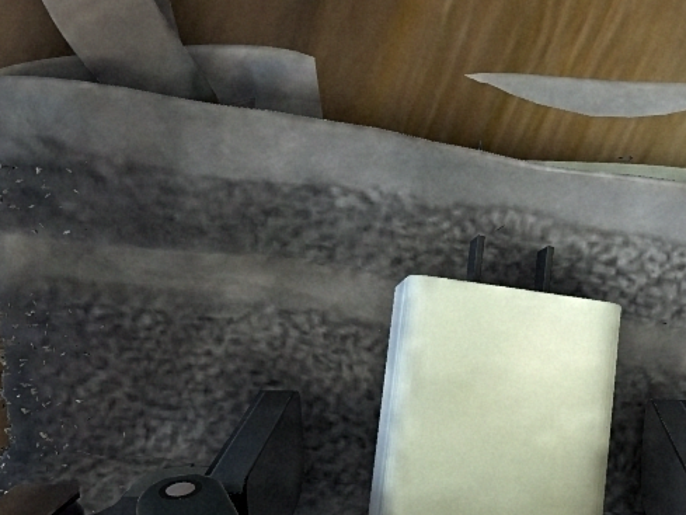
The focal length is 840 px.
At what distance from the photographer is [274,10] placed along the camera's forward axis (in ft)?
0.543

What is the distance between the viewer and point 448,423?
131mm

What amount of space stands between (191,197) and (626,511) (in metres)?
0.100

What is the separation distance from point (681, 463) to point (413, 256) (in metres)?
0.060

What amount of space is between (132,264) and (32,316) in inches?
0.81

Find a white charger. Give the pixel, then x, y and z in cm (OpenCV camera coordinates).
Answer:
(526, 484), at (2.9, 3.7, 13.0)

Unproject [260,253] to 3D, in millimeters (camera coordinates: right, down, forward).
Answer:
(-14, 0, 159)

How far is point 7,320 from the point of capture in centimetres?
16.7

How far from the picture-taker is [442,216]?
150mm

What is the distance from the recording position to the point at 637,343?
155 mm

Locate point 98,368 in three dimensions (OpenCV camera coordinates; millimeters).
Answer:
(-45, 22, 169)

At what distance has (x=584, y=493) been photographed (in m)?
0.130

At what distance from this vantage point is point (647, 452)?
0.151 m

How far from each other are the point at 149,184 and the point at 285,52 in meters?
0.037

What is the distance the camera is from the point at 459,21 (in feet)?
0.524
